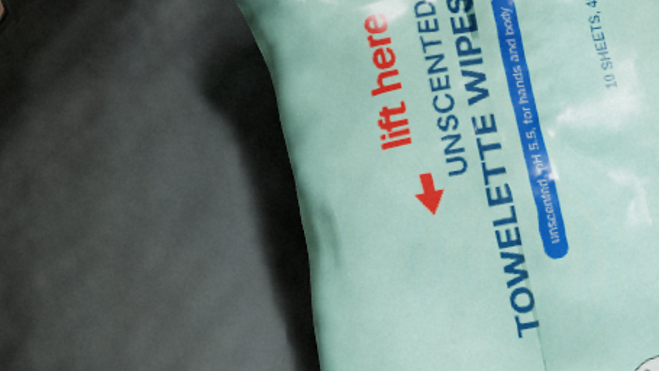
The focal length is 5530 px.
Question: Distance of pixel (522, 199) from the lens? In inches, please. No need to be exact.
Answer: Approximately 39 inches.

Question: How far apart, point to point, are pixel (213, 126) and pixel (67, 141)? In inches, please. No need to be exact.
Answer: Around 1 inch.

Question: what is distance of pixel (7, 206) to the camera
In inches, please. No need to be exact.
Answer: About 40 inches.

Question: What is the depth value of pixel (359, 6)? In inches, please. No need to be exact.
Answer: Somewhere near 39 inches.

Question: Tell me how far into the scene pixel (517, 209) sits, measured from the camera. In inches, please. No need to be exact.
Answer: About 39 inches.

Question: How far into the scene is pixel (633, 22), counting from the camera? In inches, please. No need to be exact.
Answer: Its depth is about 39 inches.

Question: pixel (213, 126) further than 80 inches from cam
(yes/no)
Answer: no

